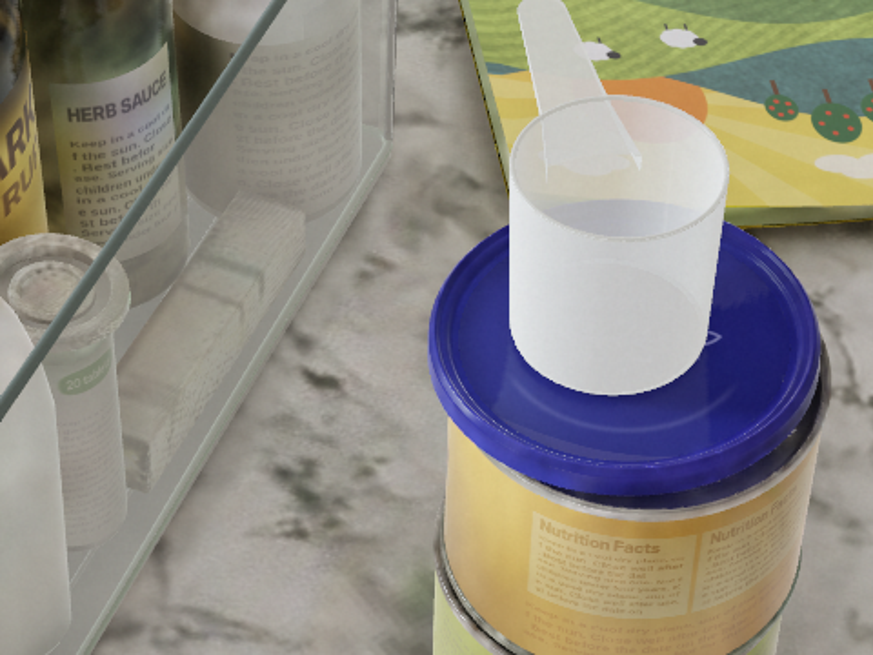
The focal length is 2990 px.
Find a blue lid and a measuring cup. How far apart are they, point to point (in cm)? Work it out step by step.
Blue lid: at (586, 430), depth ≈ 63.7 cm
Measuring cup: at (633, 282), depth ≈ 61.8 cm
Difference in the image plane ≈ 3.3 cm
Depth difference = 63.7 - 61.8 = 1.9 cm
Straight-line distance = sqrt(difference in the image plane^2 + depth difference^2) = sqrt(3.3^2 + 1.9^2) = 3.8 cm
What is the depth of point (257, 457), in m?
0.793
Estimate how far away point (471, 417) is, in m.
0.635
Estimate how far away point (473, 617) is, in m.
0.682
